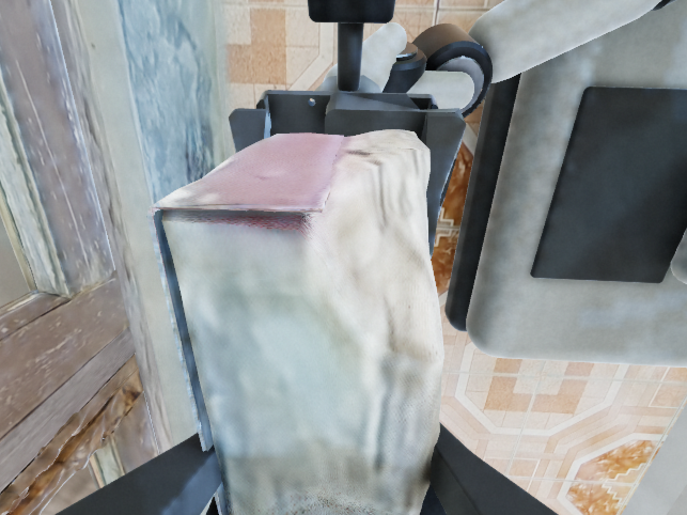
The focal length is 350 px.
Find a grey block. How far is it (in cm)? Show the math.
Position in the image: (266, 378)
Endpoints: (186, 386), (442, 368)
Size in pixels = √((442 − 186)² + (386 − 368)²) = 257 px
Physical size ≈ 4.4 cm
Depth = focal length × physical size ÷ size in pixels = 350 × 4.4 ÷ 257 = 6.0 cm
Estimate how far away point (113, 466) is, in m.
0.364
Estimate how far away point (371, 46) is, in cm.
23.7
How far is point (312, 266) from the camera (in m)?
0.048
